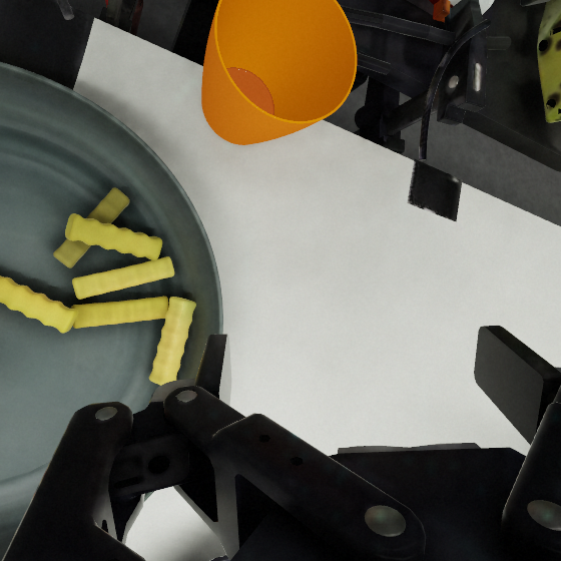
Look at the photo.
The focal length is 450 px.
Between the spot at (117, 156) and the spot at (460, 228), the one lying at greater depth is the spot at (460, 228).
The orange cup near (295, 56) is at a depth of 279 millimeters.
The camera is separated from the yellow toy fry near (96, 315) by 244 millimeters.
In the real scene, the yellow toy fry near (96, 315) and the orange cup near (295, 56) are separated by 192 millimeters, point to point.
Comparing how far the spot at (65, 243) and the spot at (109, 448) are from the camera, the farther is the spot at (65, 243).
The photo places the spot at (138, 153) at a depth of 240 millimeters.
Looking through the camera, the spot at (324, 268) is about 322 millimeters away.
From where the picture was taken, the spot at (304, 335) is about 314 millimeters away.
